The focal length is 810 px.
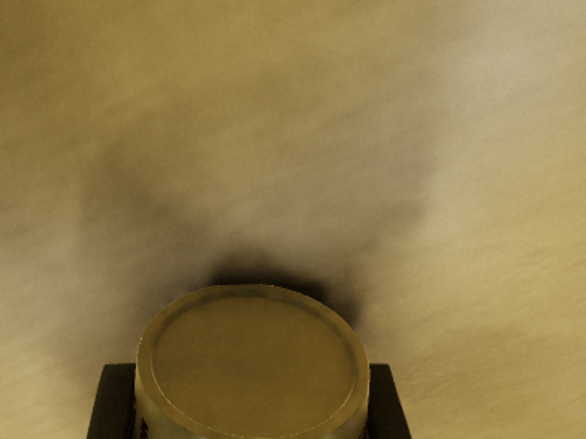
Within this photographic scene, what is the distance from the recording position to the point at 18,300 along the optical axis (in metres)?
0.142

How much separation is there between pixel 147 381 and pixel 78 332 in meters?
0.036

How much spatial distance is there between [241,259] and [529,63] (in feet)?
0.179

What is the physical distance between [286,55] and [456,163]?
0.033 metres

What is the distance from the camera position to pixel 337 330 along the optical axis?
0.133 m

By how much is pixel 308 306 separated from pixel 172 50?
0.050 meters

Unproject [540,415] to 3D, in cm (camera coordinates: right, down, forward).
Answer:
(5.2, 4.2, 17.6)

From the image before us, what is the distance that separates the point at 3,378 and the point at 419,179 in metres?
0.090

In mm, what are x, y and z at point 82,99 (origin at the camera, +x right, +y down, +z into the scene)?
(-30, -17, 115)

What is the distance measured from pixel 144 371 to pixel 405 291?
5.1 centimetres

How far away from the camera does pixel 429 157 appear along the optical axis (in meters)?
0.127

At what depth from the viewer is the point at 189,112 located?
0.118 metres

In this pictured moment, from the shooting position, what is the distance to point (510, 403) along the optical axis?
0.172 meters

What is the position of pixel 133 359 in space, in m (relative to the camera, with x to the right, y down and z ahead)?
(-0.031, 0.027, 0.155)

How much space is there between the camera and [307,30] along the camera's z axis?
0.364ft

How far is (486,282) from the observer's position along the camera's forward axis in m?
0.147

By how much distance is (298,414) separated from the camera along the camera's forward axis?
11.8 cm

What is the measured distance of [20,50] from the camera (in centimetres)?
10.9
